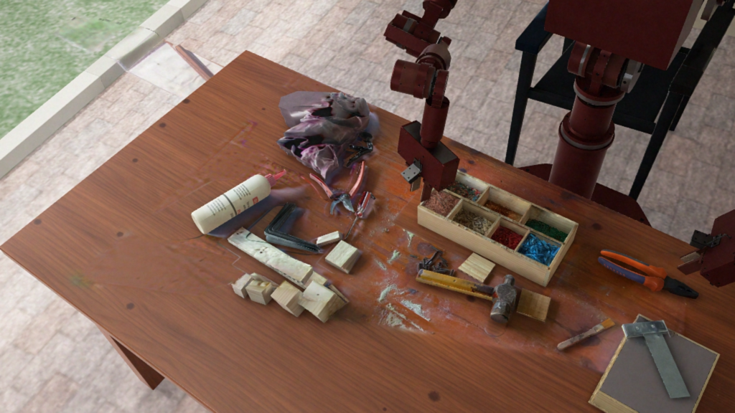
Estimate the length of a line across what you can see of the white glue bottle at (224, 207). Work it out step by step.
Actual size ≈ 19.1 cm
Endpoints: (196, 224), (268, 182)
Apparent size = √((268 - 196)² + (224 - 182)²) = 83 px
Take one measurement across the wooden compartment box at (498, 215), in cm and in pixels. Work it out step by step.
Actual size ≈ 15.5 cm
Endpoints: (480, 254), (510, 193)
Apparent size = √((510 - 480)² + (254 - 193)²) = 68 px
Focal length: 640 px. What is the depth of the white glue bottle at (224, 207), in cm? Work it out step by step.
Depth = focal length · actual size / apparent size = 640 · 19.1 / 83 = 147.3 cm
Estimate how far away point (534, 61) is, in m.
2.15
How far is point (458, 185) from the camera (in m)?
1.48
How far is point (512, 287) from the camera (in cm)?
129.1
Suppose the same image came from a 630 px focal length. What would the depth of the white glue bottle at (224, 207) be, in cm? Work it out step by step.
Depth = focal length · actual size / apparent size = 630 · 19.1 / 83 = 145.0 cm
